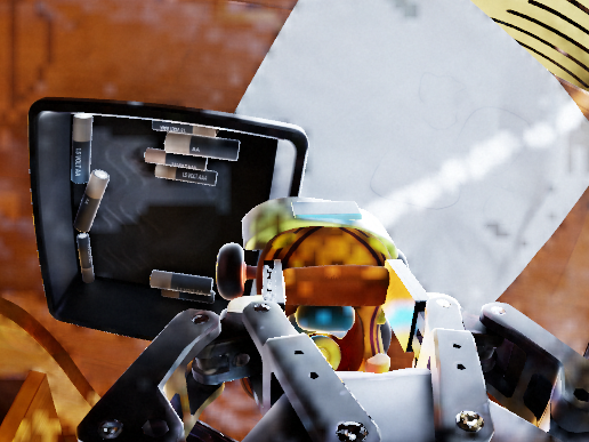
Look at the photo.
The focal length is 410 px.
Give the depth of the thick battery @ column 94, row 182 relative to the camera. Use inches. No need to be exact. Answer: 10
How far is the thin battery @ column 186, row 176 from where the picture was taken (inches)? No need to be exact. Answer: 11
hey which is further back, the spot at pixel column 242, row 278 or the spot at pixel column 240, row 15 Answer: spot at pixel column 240, row 15
